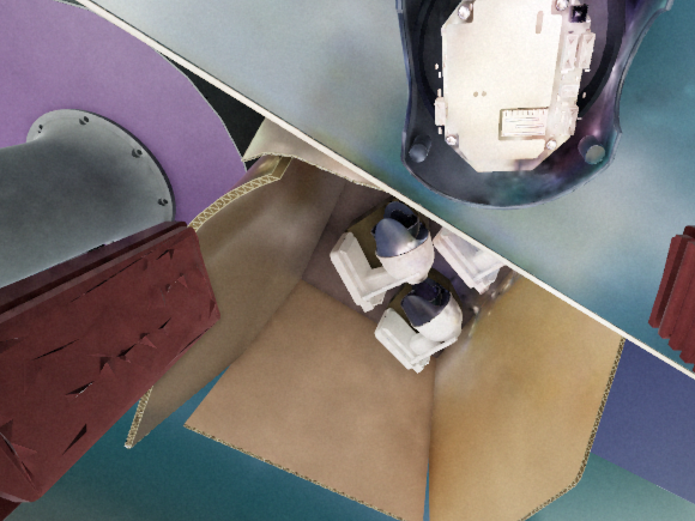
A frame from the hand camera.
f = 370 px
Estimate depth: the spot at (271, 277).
65.4 centimeters
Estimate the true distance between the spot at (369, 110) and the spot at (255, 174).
13.8 centimeters
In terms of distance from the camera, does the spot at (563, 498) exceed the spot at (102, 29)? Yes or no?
yes
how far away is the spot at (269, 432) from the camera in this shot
66.9 centimeters
